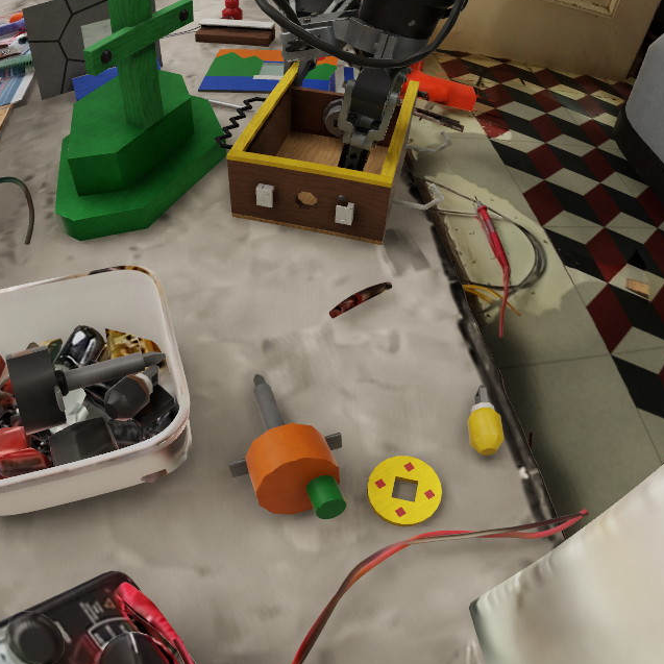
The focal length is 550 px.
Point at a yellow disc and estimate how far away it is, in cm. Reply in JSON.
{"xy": [426, 505], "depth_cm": 30.7}
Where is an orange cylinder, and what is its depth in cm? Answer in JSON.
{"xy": [298, 459], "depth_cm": 26.9}
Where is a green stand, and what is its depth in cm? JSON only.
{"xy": [144, 117], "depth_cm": 41.3}
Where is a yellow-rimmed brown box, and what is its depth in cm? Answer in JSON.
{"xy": [273, 172], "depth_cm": 41.2}
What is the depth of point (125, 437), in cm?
30.3
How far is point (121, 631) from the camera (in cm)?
19.6
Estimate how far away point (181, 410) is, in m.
0.263
